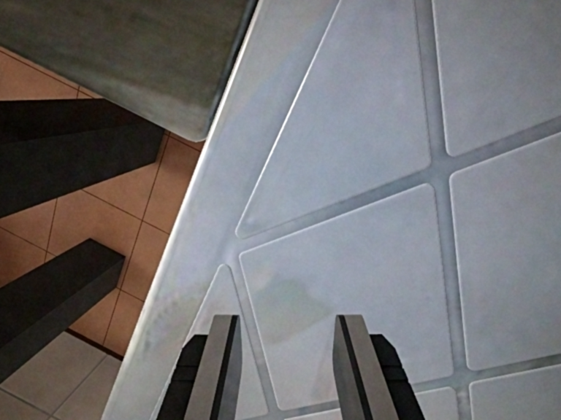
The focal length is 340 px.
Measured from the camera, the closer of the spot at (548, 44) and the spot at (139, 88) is the spot at (548, 44).
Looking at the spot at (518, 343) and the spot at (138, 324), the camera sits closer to the spot at (518, 343).
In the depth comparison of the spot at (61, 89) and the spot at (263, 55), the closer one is the spot at (263, 55).
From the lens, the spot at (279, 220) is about eighteen centimetres away.
